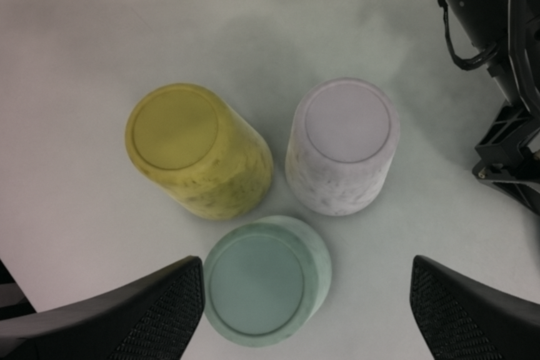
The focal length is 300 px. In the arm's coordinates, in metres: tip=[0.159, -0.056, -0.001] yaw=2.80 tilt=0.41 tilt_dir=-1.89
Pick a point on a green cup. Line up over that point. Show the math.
Green cup: at (282, 258)
Where the gripper would land: (308, 271)
Offset right in the picture ≈ -0.012 m
Offset up in the picture ≈ 0.006 m
Picture right, in the arm's axes = (cos(yaw), sin(yaw)) = (cos(2.80), sin(2.80)) = (-0.942, 0.335)
Picture up, in the arm's axes = (-sin(yaw), cos(yaw)) = (-0.335, -0.942)
Move = offset right × picture right + offset up × picture up = -0.012 × (-0.942, 0.335) + 0.006 × (-0.335, -0.942) = (0.009, -0.010) m
New position = tip + move = (0.159, -0.056) + (0.009, -0.010) = (0.168, -0.066) m
Distance to move = √(0.009² + (-0.010)²) = 0.013 m
Lined up to begin with (within 0.02 m)? 0.013 < 0.02, so yes
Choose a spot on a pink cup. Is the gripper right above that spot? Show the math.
Pink cup: at (357, 134)
Where the gripper would land: (308, 271)
Offset right in the picture ≈ 0.025 m
Offset up in the picture ≈ 0.067 m
Picture right, in the arm's axes = (cos(yaw), sin(yaw)) = (cos(2.80), sin(2.80)) = (-0.942, 0.335)
Picture up, in the arm's axes = (-sin(yaw), cos(yaw)) = (-0.335, -0.942)
Move = offset right × picture right + offset up × picture up = 0.025 × (-0.942, 0.335) + 0.067 × (-0.335, -0.942) = (-0.046, -0.055) m
New position = tip + move = (0.159, -0.056) + (-0.046, -0.055) = (0.113, -0.111) m
Distance to move = √((-0.046)² + (-0.055)²) = 0.072 m
Lined up (within 0.02 m)? 0.072 ≥ 0.02, so no
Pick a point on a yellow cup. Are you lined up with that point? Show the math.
Yellow cup: at (165, 129)
Where the gripper would land: (308, 271)
Offset right in the picture ≈ -0.074 m
Offset up in the picture ≈ 0.070 m
Picture right, in the arm's axes = (cos(yaw), sin(yaw)) = (cos(2.80), sin(2.80)) = (-0.942, 0.335)
Picture up, in the arm's axes = (-sin(yaw), cos(yaw)) = (-0.335, -0.942)
Move = offset right × picture right + offset up × picture up = -0.074 × (-0.942, 0.335) + 0.070 × (-0.335, -0.942) = (0.046, -0.091) m
New position = tip + move = (0.159, -0.056) + (0.046, -0.091) = (0.205, -0.147) m
Distance to move = √(0.046² + (-0.091)²) = 0.102 m
Lined up (within 0.02 m)? 0.102 ≥ 0.02, so no
